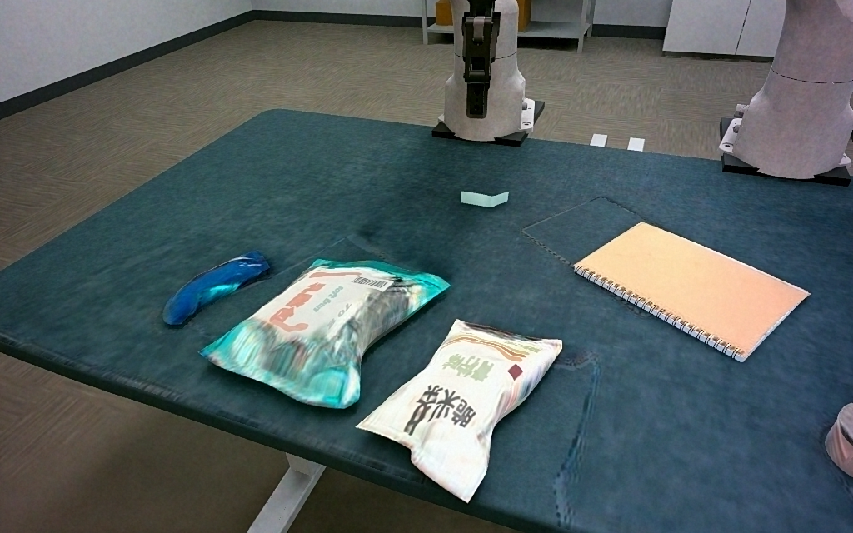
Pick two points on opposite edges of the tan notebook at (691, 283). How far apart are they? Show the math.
Real size ≈ 20.9 cm
Opposite edges: (610, 241), (775, 327)
Size in pixels = √((775 - 610)² + (327 - 241)²) = 186 px
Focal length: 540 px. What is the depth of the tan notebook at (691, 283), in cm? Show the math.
Distance from the camera = focal length · real size / size in pixels = 540 · 20.9 / 186 = 60.7 cm
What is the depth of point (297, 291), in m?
0.607
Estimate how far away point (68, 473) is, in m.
1.331
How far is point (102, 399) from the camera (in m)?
1.515
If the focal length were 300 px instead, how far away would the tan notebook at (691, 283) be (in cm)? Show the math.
Distance from the camera = focal length · real size / size in pixels = 300 · 20.9 / 186 = 33.7 cm
